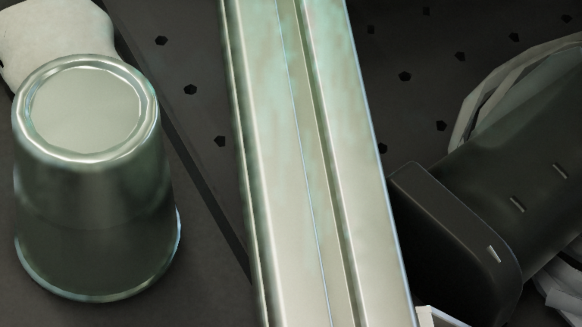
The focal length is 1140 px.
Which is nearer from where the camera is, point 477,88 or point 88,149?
point 88,149

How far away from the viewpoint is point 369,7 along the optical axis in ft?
1.454

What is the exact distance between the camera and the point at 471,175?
0.354 m

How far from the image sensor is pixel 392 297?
32.0 centimetres

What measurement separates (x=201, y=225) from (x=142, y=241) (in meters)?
0.039

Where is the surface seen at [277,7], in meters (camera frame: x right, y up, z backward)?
(-0.005, 0.055, -0.399)

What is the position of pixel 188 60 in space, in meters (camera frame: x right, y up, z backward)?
(-0.038, 0.038, -0.418)

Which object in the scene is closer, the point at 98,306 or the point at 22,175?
the point at 22,175

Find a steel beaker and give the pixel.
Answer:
(129, 233)

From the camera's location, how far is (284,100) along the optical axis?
1.175 ft

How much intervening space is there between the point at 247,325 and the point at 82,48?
0.117m

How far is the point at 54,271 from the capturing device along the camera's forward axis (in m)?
0.360

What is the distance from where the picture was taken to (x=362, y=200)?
339mm

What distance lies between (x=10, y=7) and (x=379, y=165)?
0.160 m

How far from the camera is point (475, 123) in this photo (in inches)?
16.33

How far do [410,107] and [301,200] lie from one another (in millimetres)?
94

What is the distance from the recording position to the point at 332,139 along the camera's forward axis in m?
0.351

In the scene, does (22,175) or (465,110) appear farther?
(465,110)
